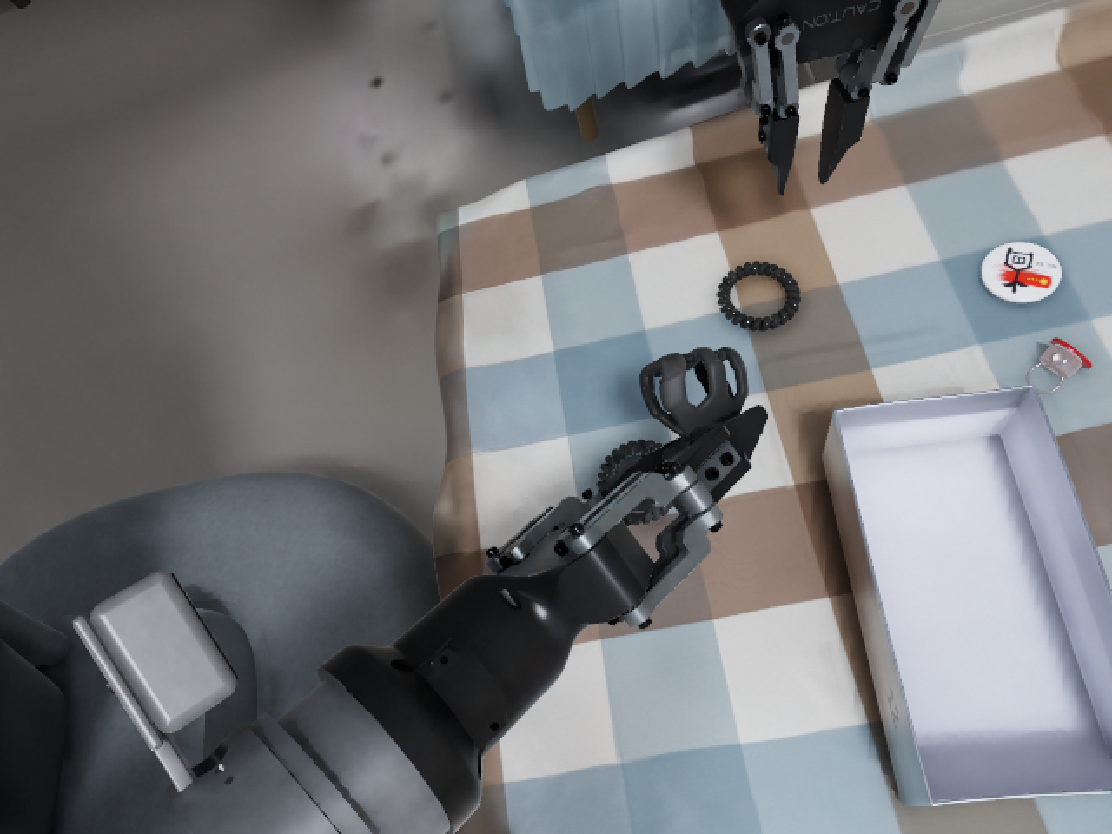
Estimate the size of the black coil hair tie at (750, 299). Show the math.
True size ≈ 5.2 cm
Opposite edges: (721, 311), (795, 281)
Size in the image = sqrt((795 - 721)^2 + (311 - 281)^2) = 80 px
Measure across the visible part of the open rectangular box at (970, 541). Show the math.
True size ≈ 19.7 cm
Opposite edges: (937, 396), (1029, 797)
Size in the image = sqrt((1029 - 937)^2 + (797 - 396)^2) = 411 px
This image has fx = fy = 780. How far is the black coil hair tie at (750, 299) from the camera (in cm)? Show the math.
Distance from the camera = focal length * true size / size in the image = 780 * 5.2 / 80 = 50.7 cm
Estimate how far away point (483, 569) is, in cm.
47.4
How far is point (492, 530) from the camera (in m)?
0.485
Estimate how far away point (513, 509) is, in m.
0.490
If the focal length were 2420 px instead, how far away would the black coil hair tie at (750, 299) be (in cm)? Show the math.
Distance from the camera = focal length * true size / size in the image = 2420 * 5.2 / 80 = 157.3 cm
